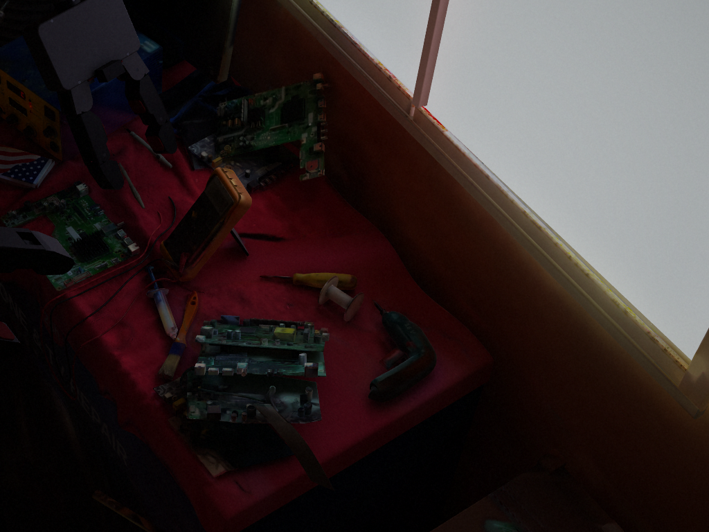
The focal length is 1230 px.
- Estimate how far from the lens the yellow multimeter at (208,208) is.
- 6.6 feet
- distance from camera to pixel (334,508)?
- 6.7 feet
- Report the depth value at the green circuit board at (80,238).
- 6.9 feet
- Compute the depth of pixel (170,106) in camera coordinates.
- 7.6 feet
